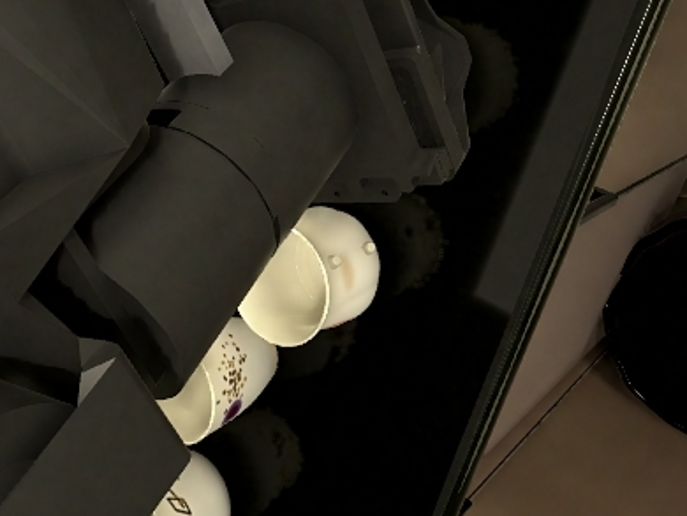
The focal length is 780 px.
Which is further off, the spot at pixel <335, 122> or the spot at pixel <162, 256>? the spot at pixel <335, 122>
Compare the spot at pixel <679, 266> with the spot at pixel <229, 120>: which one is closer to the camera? the spot at pixel <229, 120>
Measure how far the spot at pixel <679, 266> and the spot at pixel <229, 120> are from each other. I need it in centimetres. about 110.1 cm
